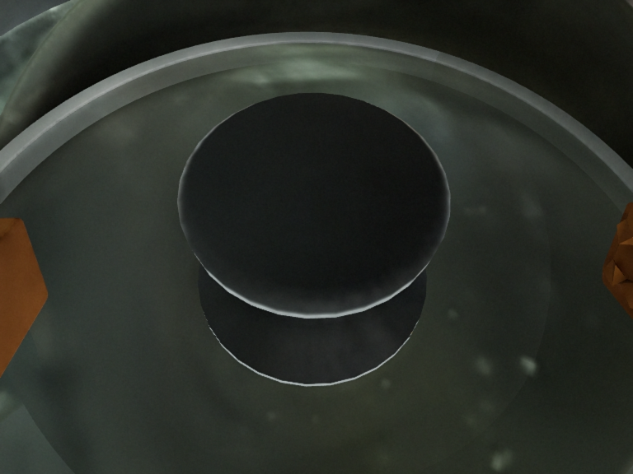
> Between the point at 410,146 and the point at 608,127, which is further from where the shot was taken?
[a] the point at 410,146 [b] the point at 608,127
b
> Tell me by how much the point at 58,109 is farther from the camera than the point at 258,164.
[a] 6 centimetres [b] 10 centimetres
a
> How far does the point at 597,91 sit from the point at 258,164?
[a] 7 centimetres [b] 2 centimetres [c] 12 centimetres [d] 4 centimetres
c
